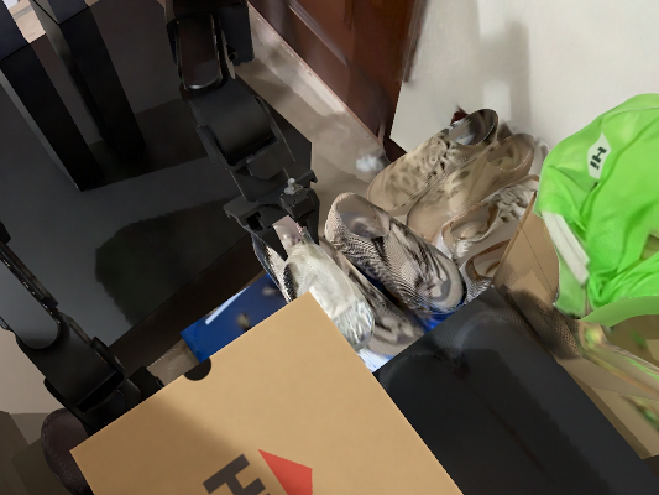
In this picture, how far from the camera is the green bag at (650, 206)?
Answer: 53.6 centimeters.
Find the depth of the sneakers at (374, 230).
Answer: 96.8 centimeters or so.
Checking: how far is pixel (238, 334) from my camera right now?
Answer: It's about 92.5 centimeters away.
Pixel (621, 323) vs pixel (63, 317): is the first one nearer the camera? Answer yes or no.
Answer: yes
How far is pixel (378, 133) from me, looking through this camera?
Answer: 149.6 centimeters.
